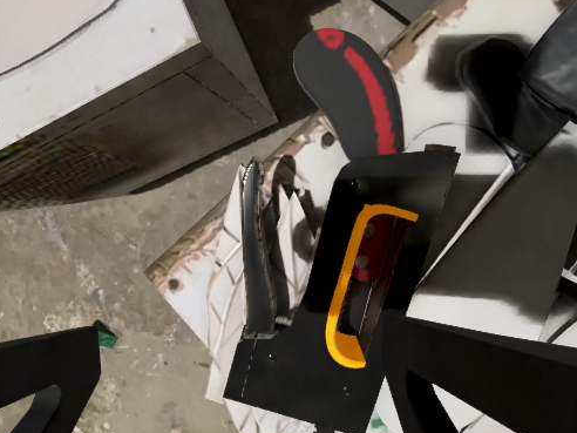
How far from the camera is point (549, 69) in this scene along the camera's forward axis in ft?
0.49

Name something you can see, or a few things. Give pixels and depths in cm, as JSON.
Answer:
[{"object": "hand saw", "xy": [344, 60], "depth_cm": 16.6}, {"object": "leaf cutout", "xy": [214, 302], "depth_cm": 20.6}, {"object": "box", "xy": [35, 140], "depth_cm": 22.2}]

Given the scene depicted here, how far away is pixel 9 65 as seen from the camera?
201 mm

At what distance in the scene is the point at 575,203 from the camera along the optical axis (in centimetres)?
17.0

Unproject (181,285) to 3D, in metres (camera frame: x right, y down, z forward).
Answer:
(-0.076, 0.049, 0.220)

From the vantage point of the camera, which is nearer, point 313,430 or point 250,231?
point 250,231

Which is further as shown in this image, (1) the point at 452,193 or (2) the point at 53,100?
(2) the point at 53,100

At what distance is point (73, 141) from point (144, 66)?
107 millimetres

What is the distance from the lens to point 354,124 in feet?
0.56

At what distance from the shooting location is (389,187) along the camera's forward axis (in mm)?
156

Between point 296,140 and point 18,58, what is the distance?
19.8 centimetres

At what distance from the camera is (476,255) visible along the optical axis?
7.17 inches

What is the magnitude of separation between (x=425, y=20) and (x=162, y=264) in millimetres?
229

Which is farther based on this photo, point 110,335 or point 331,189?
point 110,335

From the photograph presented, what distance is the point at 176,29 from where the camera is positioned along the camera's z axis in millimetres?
190

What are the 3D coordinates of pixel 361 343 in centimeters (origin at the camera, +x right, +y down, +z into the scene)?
(4.2, 7.3, 18.7)

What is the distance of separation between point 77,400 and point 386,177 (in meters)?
0.14

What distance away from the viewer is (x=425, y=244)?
16.1 cm
